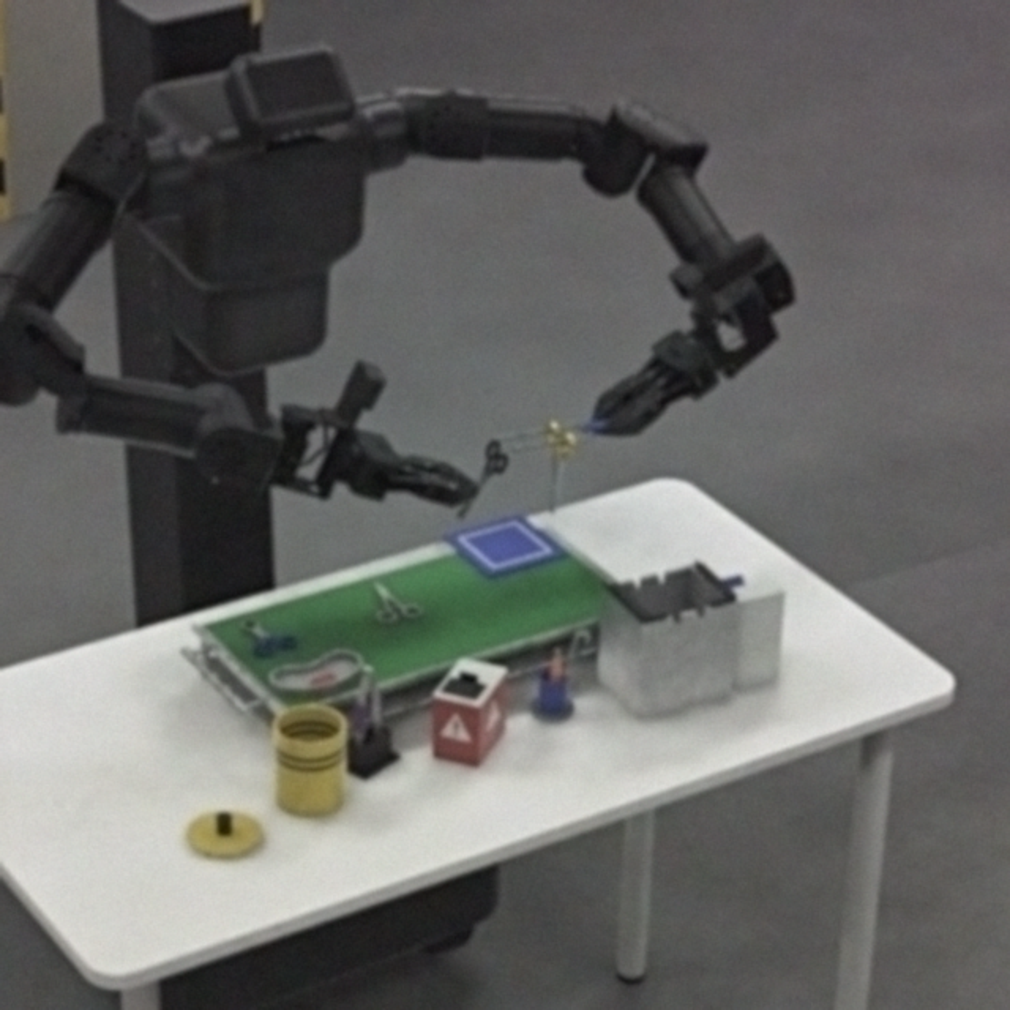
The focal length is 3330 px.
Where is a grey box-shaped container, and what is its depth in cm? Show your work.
Location: (698, 658)
Edge pixels: (598, 656), (784, 612)
Apparent size = √((784 - 598)² + (656 - 612)²) = 191 px
Actual size ≈ 23.7 cm
Depth = focal length × actual size / apparent size = 3330 × 23.7 / 191 = 413.2 cm
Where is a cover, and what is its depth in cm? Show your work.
Location: (229, 827)
Edge pixels: (186, 833), (261, 833)
Apparent size = 261 - 186 = 75 px
Actual size ≈ 8.7 cm
Depth = focal length × actual size / apparent size = 3330 × 8.7 / 75 = 386.3 cm
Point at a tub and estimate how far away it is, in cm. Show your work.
Location: (317, 778)
Edge pixels: (309, 705), (309, 819)
Apparent size = 819 - 705 = 114 px
Actual size ≈ 13.3 cm
Depth = focal length × actual size / apparent size = 3330 × 13.3 / 114 = 388.5 cm
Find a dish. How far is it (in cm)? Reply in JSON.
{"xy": [291, 685], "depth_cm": 400.4}
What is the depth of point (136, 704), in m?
4.095
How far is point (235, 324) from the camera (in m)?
4.321
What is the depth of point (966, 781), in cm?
542.1
